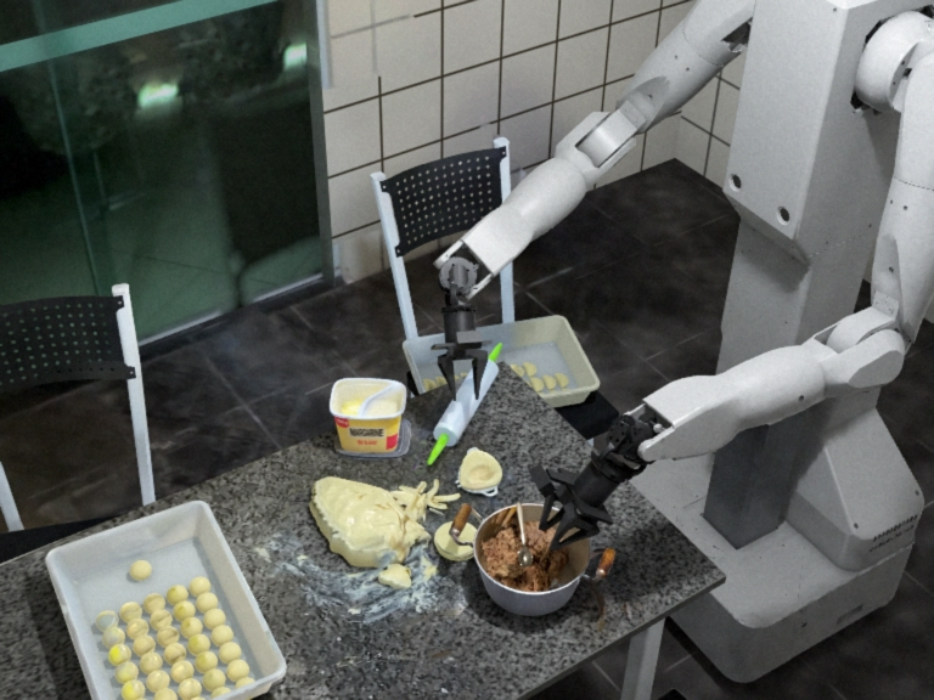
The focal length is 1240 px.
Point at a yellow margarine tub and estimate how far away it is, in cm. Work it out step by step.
Location: (367, 404)
Opposite edges: (367, 378), (367, 451)
Size in the image = 451 - 378 = 73 px
Real size ≈ 13.4 cm
Depth = focal length × real size / size in the image = 1240 × 13.4 / 73 = 227.6 cm
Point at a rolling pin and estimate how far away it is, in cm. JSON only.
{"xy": [451, 432], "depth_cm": 223.3}
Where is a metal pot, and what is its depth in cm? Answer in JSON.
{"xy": [570, 574], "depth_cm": 203.4}
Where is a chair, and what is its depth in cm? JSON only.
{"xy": [119, 372], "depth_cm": 242.1}
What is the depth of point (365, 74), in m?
3.405
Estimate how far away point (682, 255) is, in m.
3.939
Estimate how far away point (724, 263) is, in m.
3.912
